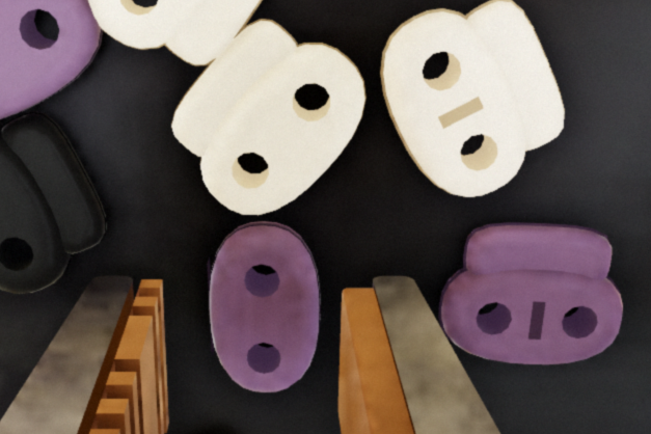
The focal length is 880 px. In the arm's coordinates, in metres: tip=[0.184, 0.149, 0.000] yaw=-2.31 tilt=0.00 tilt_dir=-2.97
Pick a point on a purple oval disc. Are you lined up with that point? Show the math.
Purple oval disc: pixel (278, 303)
Going straight down, the gripper lands at: (254, 318)
Offset right in the picture ≈ 0.003 m
Offset up in the picture ≈ 0.001 m
Picture right, in the arm's axes = (cos(yaw), sin(yaw)) = (cos(-2.31), sin(-2.31)) = (-0.674, -0.739)
Picture up, in the arm's axes = (-sin(yaw), cos(yaw)) = (0.739, -0.674)
Move = offset right * picture right + offset up * picture up = 0.003 * (-0.674, -0.739) + 0.001 * (0.739, -0.674) = (-0.001, -0.003) m
Goal = tip + move = (0.184, 0.149) + (-0.001, -0.003) = (0.183, 0.146) m
Length of the move = sqrt((-0.001)^2 + (-0.003)^2) = 0.003 m
Lined up (within 0.02 m)? 0.003 < 0.02, so yes
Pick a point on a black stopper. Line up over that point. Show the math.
Black stopper: pixel (39, 204)
Going straight down, the gripper lands at: (254, 318)
Offset right in the picture ≈ -0.022 m
Offset up in the picture ≈ 0.012 m
Picture right, in the arm's axes = (cos(yaw), sin(yaw)) = (cos(-2.31), sin(-2.31)) = (-0.674, -0.739)
Picture up, in the arm's axes = (-sin(yaw), cos(yaw)) = (0.739, -0.674)
Move = offset right * picture right + offset up * picture up = -0.022 * (-0.674, -0.739) + 0.012 * (0.739, -0.674) = (0.024, 0.008) m
Goal = tip + move = (0.184, 0.149) + (0.024, 0.008) = (0.208, 0.157) m
Length of the move = sqrt(0.024^2 + 0.008^2) = 0.025 m
Lined up before moving (within 0.02 m)? 0.025 >= 0.02, so no
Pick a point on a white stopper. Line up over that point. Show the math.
White stopper: pixel (497, 79)
Going straight down, the gripper lands at: (254, 318)
Offset right in the picture ≈ 0.025 m
Offset up in the picture ≈ 0.025 m
Picture right, in the arm's axes = (cos(yaw), sin(yaw)) = (cos(-2.31), sin(-2.31)) = (-0.674, -0.739)
Picture up, in the arm's axes = (-sin(yaw), cos(yaw)) = (0.739, -0.674)
Move = offset right * picture right + offset up * picture up = 0.025 * (-0.674, -0.739) + 0.025 * (0.739, -0.674) = (0.002, -0.035) m
Goal = tip + move = (0.184, 0.149) + (0.002, -0.035) = (0.186, 0.114) m
Length of the move = sqrt(0.002^2 + (-0.035)^2) = 0.035 m
Lined up before moving (within 0.02 m)? 0.035 >= 0.02, so no
